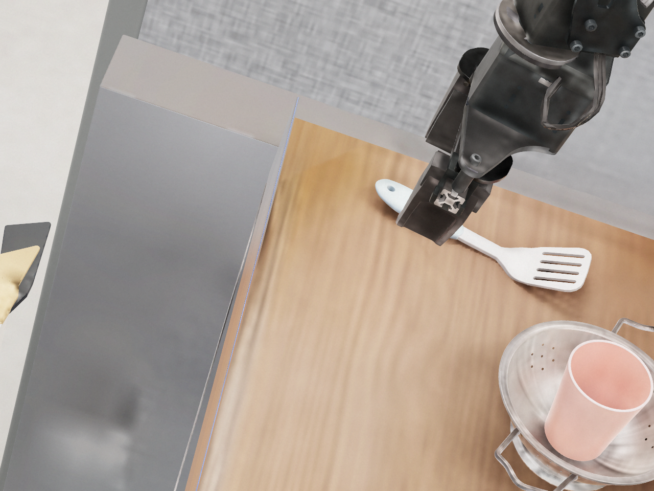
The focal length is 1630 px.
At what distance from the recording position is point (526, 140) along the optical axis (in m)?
0.709

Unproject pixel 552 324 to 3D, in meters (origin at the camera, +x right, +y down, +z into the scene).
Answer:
(0.113, 0.040, 0.815)

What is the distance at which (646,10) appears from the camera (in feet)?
2.195

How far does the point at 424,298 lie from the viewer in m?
0.854

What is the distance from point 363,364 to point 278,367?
0.045 meters

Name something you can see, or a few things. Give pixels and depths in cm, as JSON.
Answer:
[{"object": "pink tumbler", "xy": [617, 394], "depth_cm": 80.5}, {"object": "white spatula", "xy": [527, 267], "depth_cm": 88.5}]

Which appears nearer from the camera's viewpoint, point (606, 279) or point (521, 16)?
point (521, 16)

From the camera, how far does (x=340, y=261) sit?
0.855 meters

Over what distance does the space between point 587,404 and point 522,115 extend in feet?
0.490

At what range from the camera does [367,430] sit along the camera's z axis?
785mm

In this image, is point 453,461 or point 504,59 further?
point 453,461

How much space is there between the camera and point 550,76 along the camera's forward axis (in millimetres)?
686

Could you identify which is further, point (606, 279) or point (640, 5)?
point (606, 279)

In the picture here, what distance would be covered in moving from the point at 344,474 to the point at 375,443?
2.6cm

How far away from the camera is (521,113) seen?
703 millimetres

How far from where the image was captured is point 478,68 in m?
0.721

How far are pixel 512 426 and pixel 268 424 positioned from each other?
4.97 inches

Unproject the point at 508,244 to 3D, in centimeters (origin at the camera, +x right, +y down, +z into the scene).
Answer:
(10.0, 0.0, 89.9)
